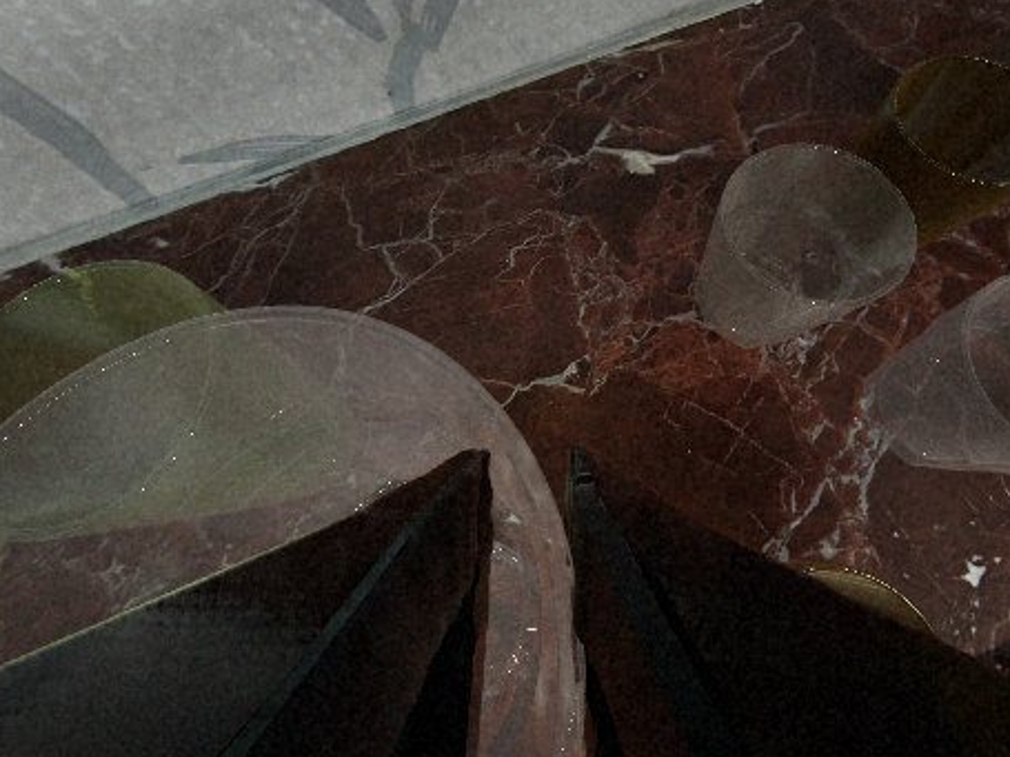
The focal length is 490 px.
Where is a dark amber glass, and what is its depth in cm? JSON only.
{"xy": [924, 136], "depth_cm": 27.7}
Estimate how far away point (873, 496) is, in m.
0.256
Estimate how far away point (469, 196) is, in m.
0.332
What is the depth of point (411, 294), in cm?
30.7
